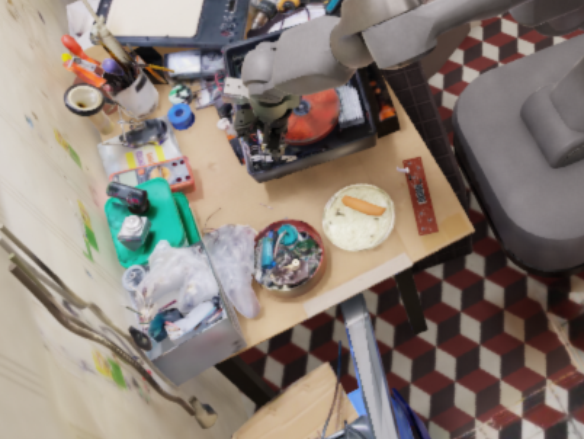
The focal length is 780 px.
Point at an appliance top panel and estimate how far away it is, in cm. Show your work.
Pixel: (163, 13)
Opposite edges: (100, 0), (249, 6)
Size in the image = sqrt((249 - 100)^2 + (6 - 0)^2) = 149 px
True size ≈ 36.9 cm
Depth = focal length * true size / size in the image = 780 * 36.9 / 149 = 193.2 cm
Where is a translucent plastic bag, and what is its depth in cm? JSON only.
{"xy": [222, 247], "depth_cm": 152.9}
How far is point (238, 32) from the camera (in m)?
1.801
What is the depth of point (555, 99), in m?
1.957
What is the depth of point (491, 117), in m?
2.077
